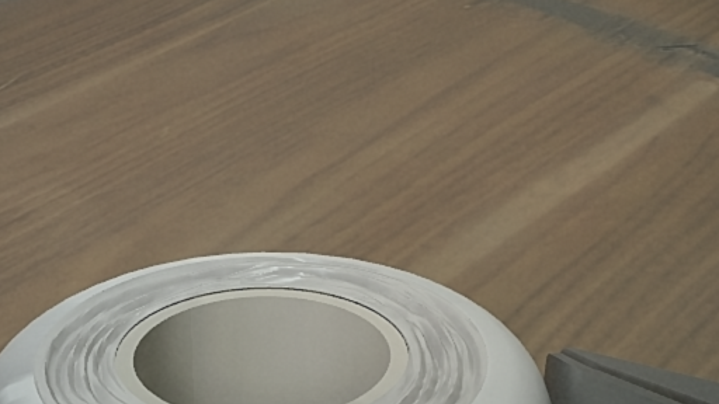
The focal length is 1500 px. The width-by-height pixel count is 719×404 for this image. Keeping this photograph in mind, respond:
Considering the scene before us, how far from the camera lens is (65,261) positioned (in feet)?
1.534

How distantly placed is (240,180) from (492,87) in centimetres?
10.9

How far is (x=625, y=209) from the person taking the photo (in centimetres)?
49.1

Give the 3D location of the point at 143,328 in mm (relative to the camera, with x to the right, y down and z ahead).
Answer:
(-18, 10, 123)

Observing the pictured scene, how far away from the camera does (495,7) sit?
612mm

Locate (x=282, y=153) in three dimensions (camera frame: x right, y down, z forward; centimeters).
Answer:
(-2.7, -1.7, 52.0)

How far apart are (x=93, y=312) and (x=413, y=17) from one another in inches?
19.20

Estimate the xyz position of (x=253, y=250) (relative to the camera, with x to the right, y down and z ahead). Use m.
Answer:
(-0.033, 0.015, 0.472)

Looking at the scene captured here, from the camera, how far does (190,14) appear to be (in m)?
0.607

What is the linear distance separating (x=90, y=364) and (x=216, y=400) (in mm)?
17

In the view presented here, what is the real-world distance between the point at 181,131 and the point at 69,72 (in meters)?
0.064

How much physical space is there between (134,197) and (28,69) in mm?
101

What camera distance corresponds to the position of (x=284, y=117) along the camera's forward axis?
540 millimetres

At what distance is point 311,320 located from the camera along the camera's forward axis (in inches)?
5.08

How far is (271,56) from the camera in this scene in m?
0.577

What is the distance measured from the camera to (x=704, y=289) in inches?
17.95

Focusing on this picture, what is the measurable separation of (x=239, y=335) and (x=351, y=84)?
1.420ft

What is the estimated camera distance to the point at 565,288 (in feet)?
1.498
